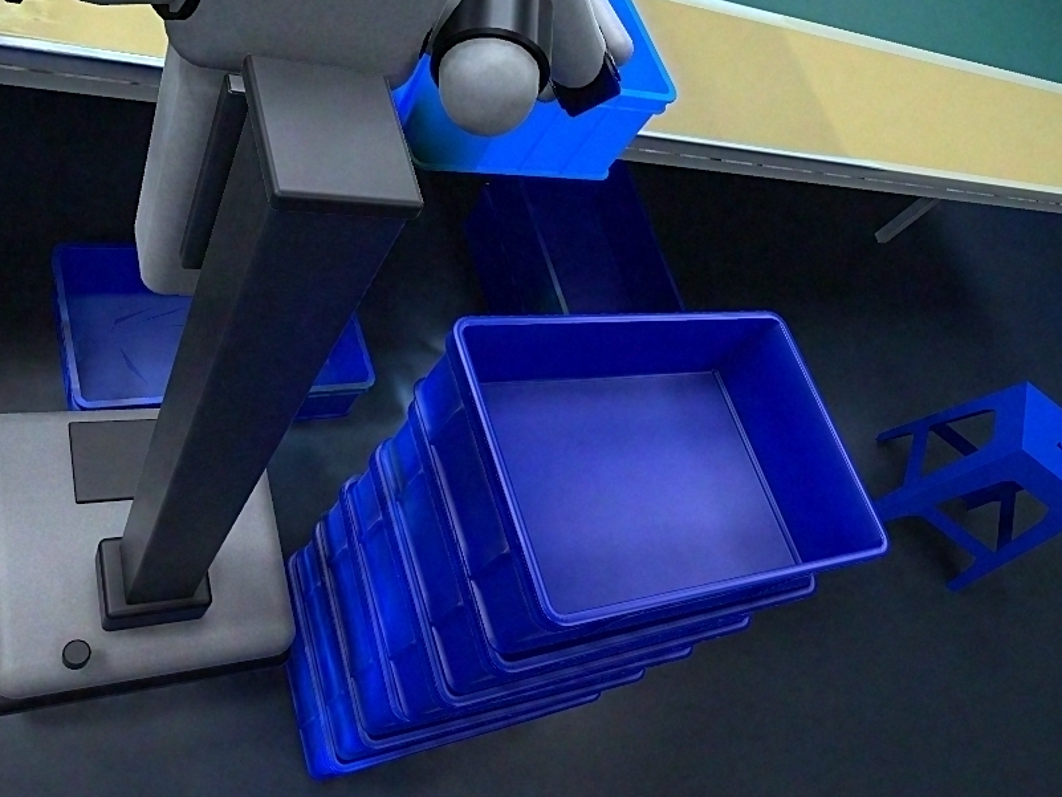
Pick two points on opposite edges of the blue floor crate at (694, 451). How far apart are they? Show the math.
True size ~ 40.2 cm
Opposite edges: (616, 314), (685, 612)
Size in the image = sqrt((685 - 616)**2 + (612 - 314)**2) = 306 px
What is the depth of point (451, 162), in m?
1.256
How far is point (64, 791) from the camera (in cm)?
144.8
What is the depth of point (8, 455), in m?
1.451
